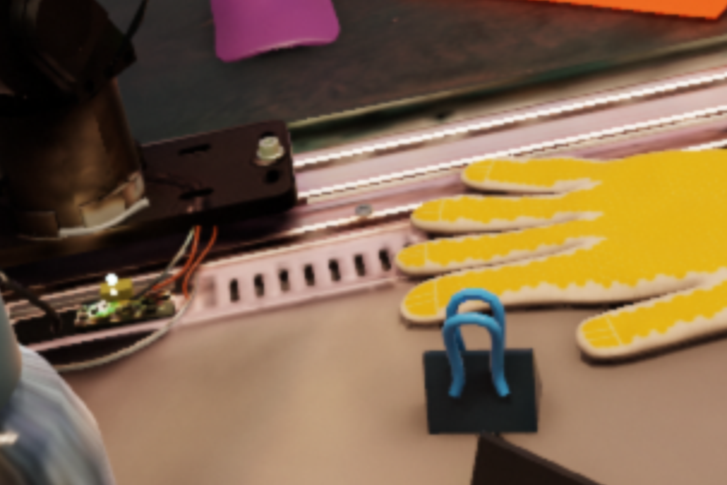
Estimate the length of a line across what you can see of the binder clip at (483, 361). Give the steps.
Actual size ≈ 4.1 cm
Opposite edges: (422, 361), (537, 361)
Apparent size = 537 - 422 = 115 px
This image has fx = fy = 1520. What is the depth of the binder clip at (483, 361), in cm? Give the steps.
Depth = focal length · actual size / apparent size = 1520 · 4.1 / 115 = 54.2 cm
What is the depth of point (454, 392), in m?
0.548
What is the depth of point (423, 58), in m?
0.804
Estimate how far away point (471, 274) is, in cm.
62.1
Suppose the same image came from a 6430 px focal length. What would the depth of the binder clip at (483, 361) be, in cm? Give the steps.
Depth = focal length · actual size / apparent size = 6430 · 4.1 / 115 = 229.2 cm
